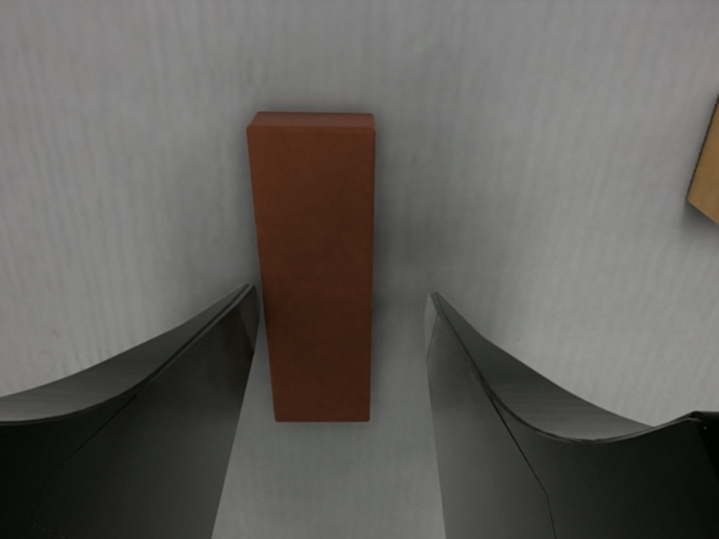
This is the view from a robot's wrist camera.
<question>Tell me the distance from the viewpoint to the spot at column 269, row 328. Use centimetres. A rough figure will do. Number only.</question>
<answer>15</answer>
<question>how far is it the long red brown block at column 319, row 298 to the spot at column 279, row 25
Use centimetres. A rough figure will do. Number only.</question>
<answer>7</answer>
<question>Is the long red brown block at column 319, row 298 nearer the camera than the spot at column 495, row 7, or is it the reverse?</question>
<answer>spot at column 495, row 7</answer>
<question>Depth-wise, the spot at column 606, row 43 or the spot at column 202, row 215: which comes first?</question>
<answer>spot at column 606, row 43</answer>
